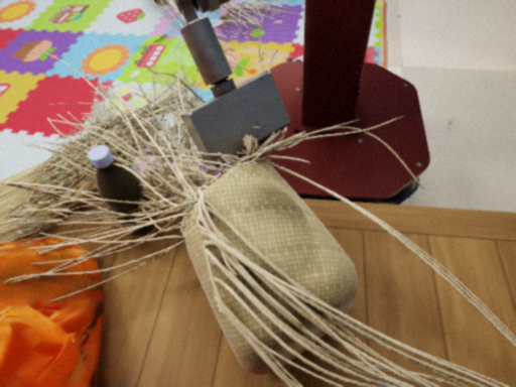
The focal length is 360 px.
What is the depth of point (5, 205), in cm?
69.3
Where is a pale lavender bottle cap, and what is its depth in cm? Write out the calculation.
Pixel: (97, 156)
Edge pixels: (94, 147), (107, 166)
Apparent size = sqrt((107 - 94)**2 + (166 - 147)**2) = 23 px
True size ~ 3.6 cm
Distance = focal length * true size / apparent size = 360 * 3.6 / 23 = 56.3 cm
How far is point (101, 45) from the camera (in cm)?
194.1
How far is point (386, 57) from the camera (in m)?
1.688
